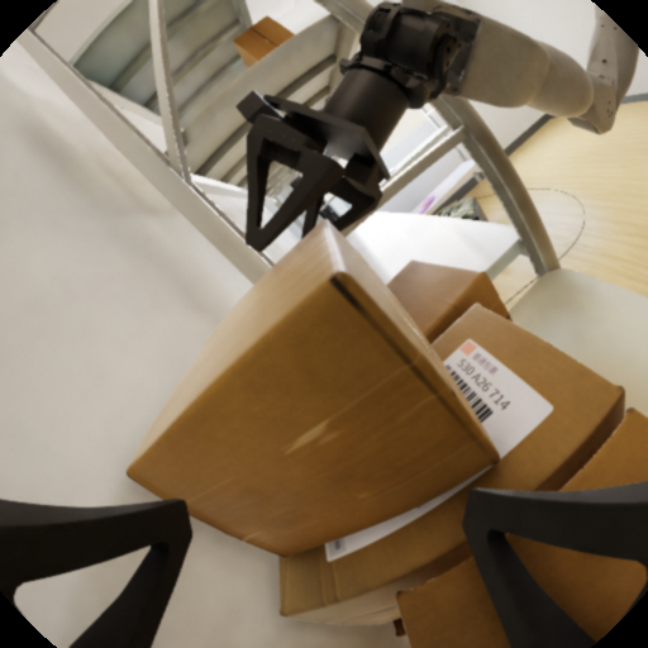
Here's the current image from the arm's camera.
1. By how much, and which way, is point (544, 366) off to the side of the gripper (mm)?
102 millimetres to the right.
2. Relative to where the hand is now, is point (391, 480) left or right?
Right.
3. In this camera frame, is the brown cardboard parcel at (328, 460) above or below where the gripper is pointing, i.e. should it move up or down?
Up.
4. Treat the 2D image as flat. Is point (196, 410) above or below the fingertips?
Above.
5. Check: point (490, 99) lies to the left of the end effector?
Nope.
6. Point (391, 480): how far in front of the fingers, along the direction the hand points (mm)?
Approximately 28 millimetres.
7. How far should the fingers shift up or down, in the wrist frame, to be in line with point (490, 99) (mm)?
278 millimetres up.
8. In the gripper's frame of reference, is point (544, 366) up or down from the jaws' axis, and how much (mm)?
38 millimetres up.
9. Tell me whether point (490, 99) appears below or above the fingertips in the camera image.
Above.
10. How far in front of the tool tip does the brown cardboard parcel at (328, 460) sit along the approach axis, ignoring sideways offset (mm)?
Approximately 21 millimetres.
